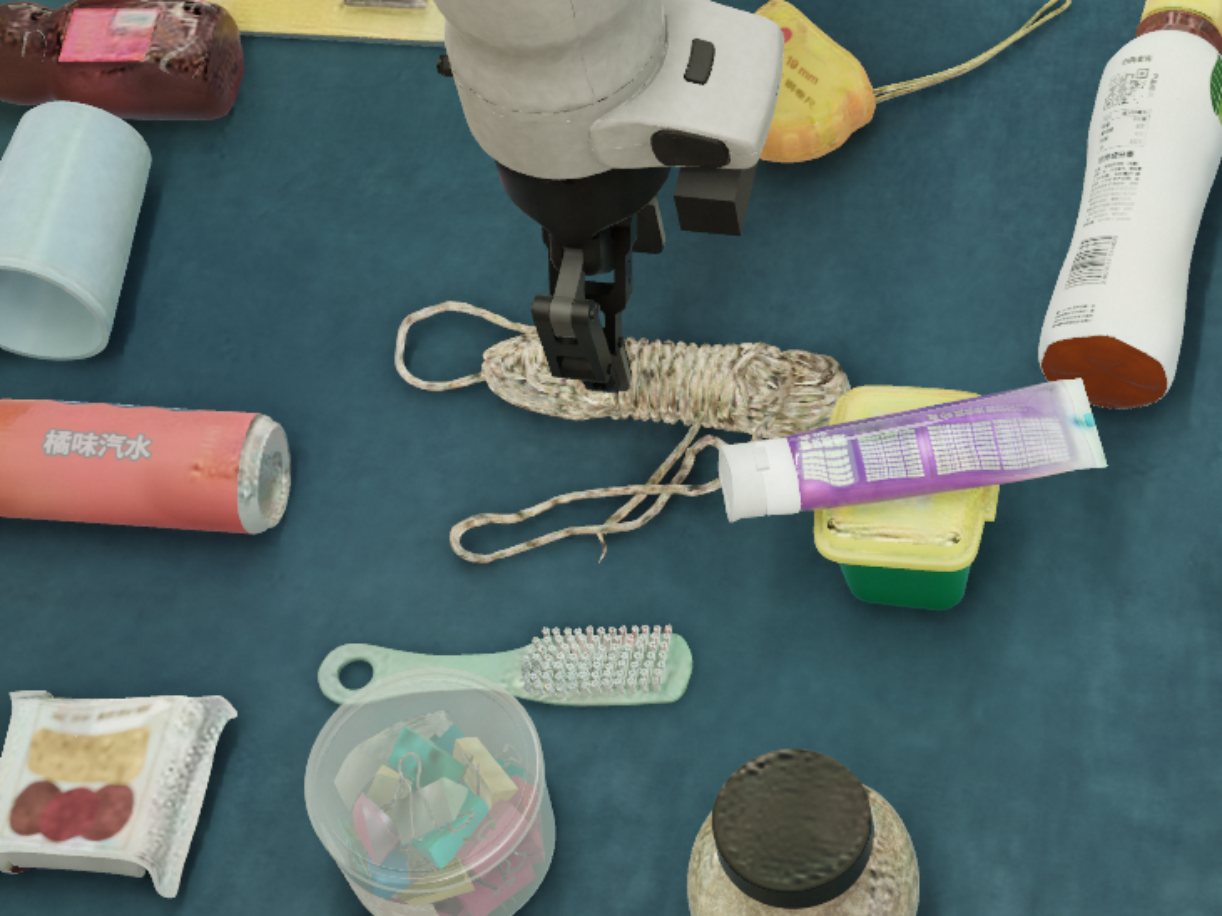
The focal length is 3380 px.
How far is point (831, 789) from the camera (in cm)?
137.2
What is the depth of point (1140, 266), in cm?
154.7
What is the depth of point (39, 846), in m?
1.47
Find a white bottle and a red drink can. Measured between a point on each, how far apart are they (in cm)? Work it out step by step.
White bottle: pixel (1177, 89), depth ≈ 159.7 cm
Red drink can: pixel (216, 475), depth ≈ 153.4 cm
Gap across the image ≈ 47.8 cm
Depth gap = 159.7 − 153.4 = 6.3 cm
Distance = √(gap across the image² + depth gap²) = √(47.8² + 6.3²) = 48.2 cm
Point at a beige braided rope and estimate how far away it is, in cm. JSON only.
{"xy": [808, 388], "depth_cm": 155.4}
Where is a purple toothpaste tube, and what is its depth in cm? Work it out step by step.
Position in the image: (913, 438)
Edges: (720, 483), (1094, 421)
Size in pixels = √((1094 − 720)² + (483 − 421)²) = 379 px
Actual size ≈ 16.7 cm
Depth = focal length × actual size / size in pixels = 3380 × 16.7 / 379 = 148.9 cm
